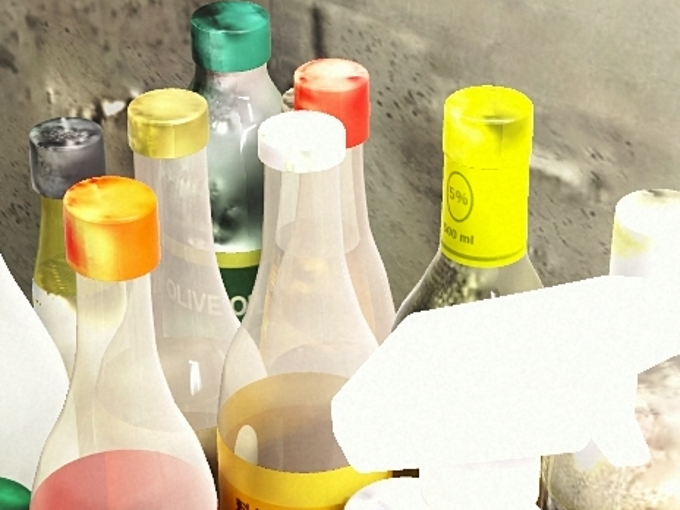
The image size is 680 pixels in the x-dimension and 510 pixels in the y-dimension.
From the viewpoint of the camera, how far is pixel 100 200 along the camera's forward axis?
0.61 meters

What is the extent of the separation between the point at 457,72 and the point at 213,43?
101 mm

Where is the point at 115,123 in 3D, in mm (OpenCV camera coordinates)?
(-107, -62, 905)

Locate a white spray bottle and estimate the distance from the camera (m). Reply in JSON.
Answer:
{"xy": [490, 431], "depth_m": 0.507}

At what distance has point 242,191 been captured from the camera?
0.80 m

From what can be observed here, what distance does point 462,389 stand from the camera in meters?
0.50

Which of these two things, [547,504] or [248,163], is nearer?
[547,504]

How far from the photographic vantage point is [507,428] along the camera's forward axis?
0.51 metres

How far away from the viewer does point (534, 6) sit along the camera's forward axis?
75.4cm

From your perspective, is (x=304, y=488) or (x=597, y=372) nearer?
(x=597, y=372)

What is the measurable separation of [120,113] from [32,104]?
5.5 centimetres

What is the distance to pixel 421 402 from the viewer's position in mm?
496

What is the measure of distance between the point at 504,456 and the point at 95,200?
172mm

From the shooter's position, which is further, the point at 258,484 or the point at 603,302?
the point at 258,484

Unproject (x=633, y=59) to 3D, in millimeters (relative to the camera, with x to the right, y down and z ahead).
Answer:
(113, -75, 740)

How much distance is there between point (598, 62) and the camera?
749mm

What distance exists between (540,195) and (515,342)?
302 mm

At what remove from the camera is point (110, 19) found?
2.879 ft
